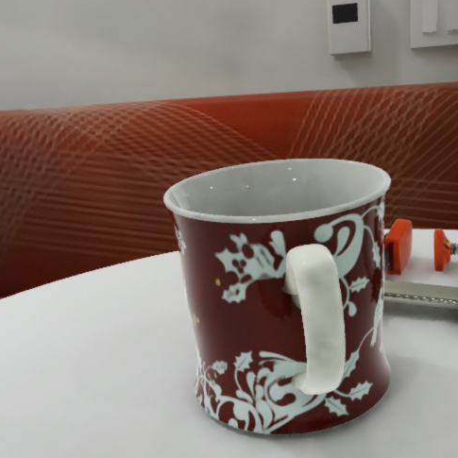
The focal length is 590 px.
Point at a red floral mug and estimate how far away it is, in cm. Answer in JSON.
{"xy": [318, 348], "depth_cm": 17.7}
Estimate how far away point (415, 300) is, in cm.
32.1
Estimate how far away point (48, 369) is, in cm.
30.8
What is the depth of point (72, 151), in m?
1.018
